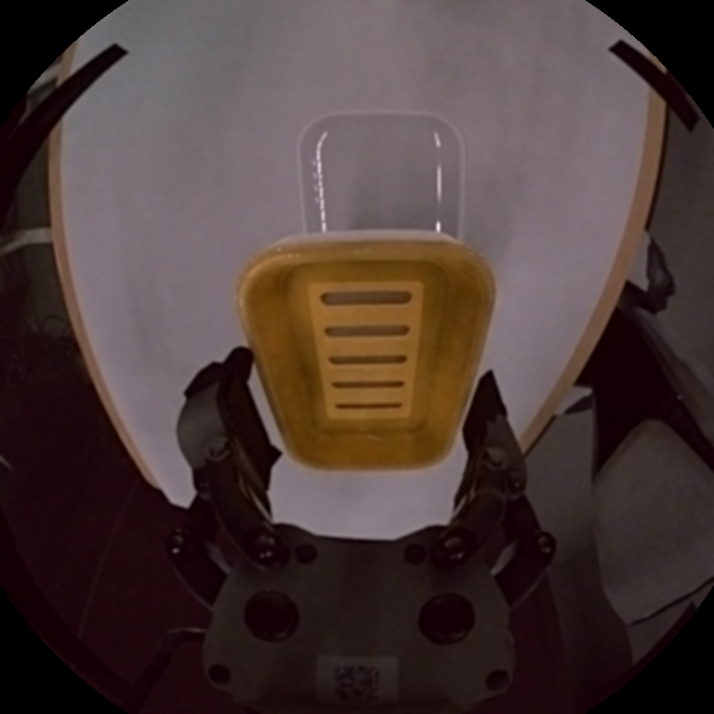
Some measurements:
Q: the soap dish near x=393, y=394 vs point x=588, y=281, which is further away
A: It's point x=588, y=281.
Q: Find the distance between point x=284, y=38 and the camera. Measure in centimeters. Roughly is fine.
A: 10 cm from the camera.
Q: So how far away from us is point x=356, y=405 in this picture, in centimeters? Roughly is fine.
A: The camera is 17 cm from point x=356, y=405.
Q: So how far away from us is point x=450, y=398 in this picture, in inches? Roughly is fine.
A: The depth is 5 in.
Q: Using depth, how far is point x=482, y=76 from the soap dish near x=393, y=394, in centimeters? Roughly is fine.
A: Estimated: 21 cm.
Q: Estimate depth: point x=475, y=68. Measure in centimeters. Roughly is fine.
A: The camera is 11 cm from point x=475, y=68.
